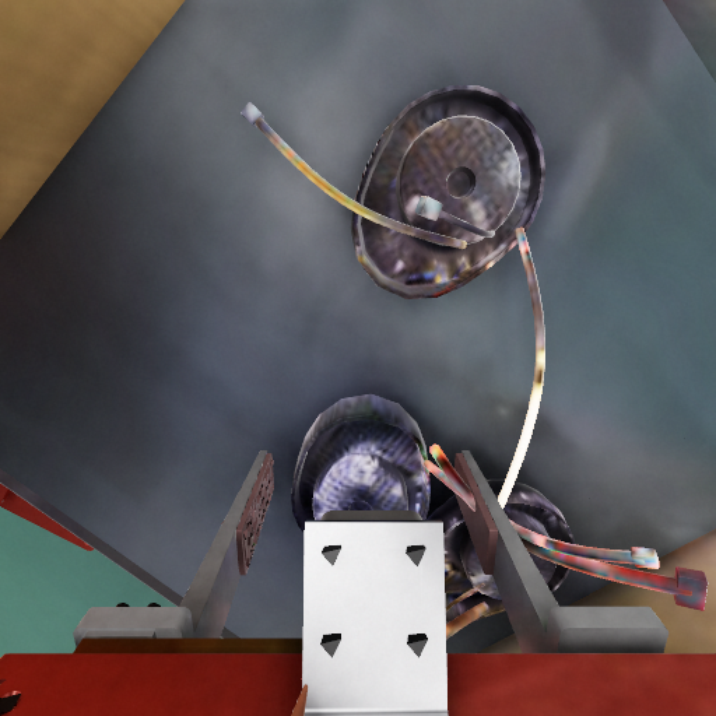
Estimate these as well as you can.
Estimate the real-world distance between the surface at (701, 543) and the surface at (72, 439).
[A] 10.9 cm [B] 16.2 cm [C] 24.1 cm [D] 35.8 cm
D
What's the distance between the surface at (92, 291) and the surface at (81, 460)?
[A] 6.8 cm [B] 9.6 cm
B
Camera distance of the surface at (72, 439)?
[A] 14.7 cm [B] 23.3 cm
B
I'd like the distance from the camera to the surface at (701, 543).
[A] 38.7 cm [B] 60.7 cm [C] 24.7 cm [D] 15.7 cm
C
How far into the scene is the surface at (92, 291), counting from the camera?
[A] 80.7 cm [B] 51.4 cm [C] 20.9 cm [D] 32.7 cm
C
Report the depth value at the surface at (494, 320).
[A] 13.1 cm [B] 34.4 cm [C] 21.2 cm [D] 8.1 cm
C
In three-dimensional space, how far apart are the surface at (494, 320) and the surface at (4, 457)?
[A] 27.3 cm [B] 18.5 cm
A
